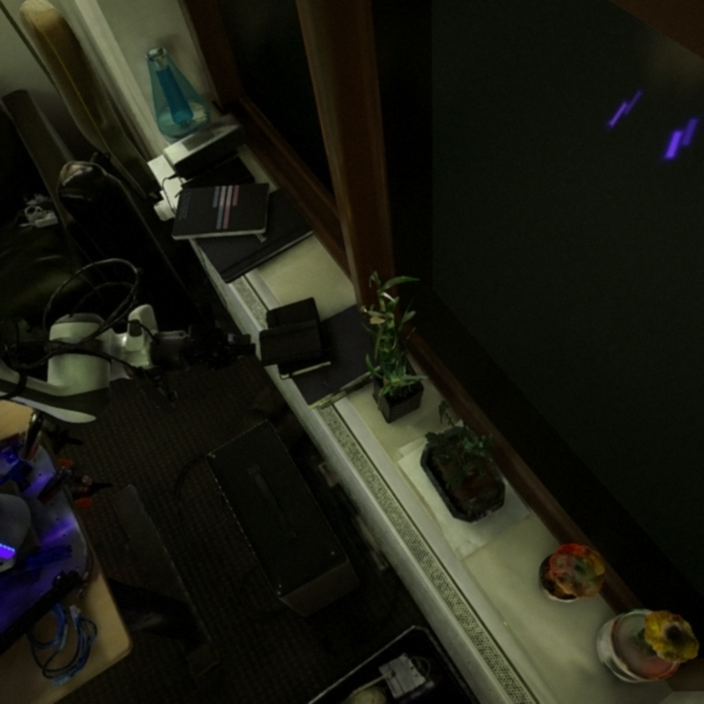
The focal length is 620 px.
- Camera-to-yellow cactus near x=643, y=644 range? (Unit: metres) Digits only.
= 0.76
- Can you tell how much farther the camera is from the translucent blue container near x=170, y=84 than from the black notebook near x=293, y=347? (Unit: metres) Digits only.
= 0.20
- Camera-to-book near x=197, y=213 range? (Unit: metres) Digits only.
= 1.29
- Tell me the distance between the camera and the large black box near x=243, y=463. (Unit: metres) Digits only.
= 1.73
- From the camera's viewpoint, is the green plant near x=470, y=495 closer in than the point at x=84, y=504?
= Yes.
- I want to know how far the point at x=219, y=229 is from the camera. (Unit: metres) Digits only.
= 1.26
- Which is further into the scene, the point at x=142, y=464 or the bamboo plant near x=399, y=372?
= point at x=142, y=464
